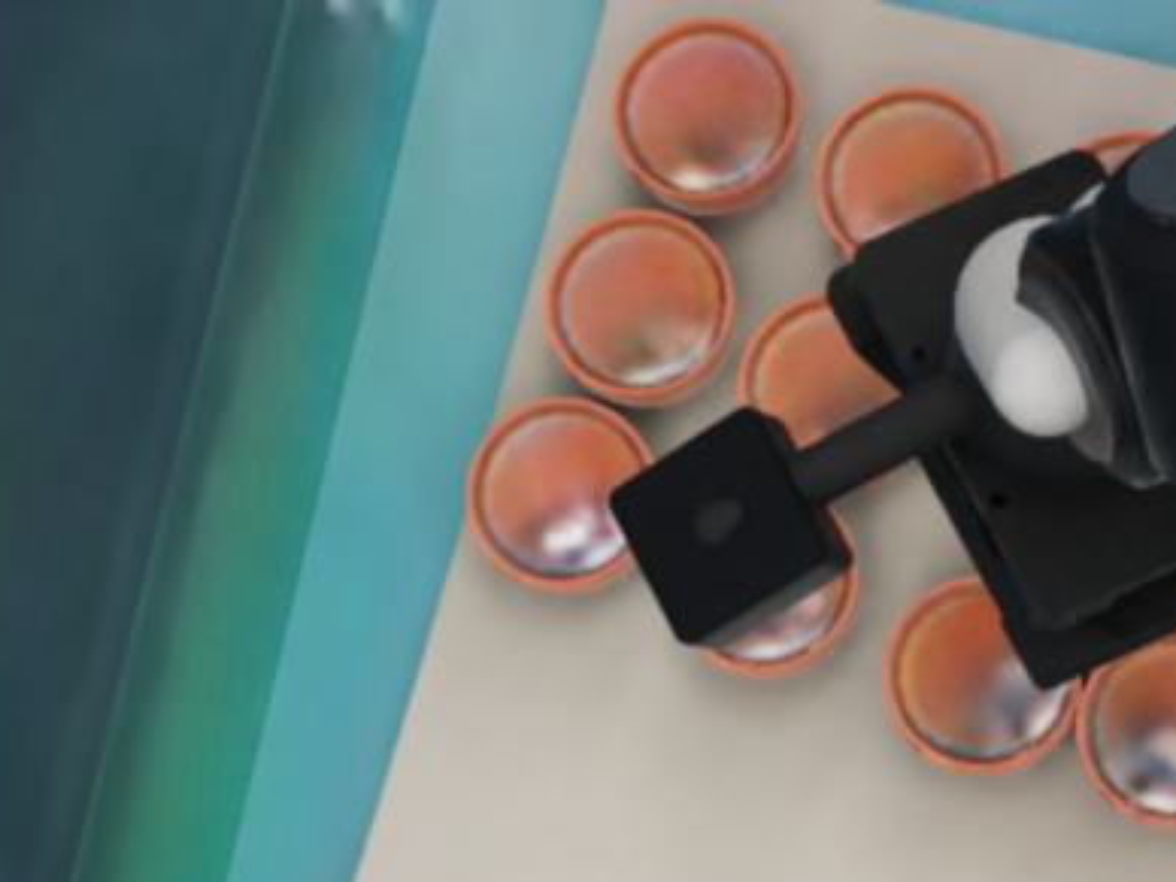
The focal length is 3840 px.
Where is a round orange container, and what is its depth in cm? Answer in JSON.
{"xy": [553, 471], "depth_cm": 112.4}
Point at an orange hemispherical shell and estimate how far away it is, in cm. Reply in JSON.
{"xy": [1165, 728], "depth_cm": 108.1}
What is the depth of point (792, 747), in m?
1.132
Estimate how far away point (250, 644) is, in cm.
116.6
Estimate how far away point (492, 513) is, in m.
1.126
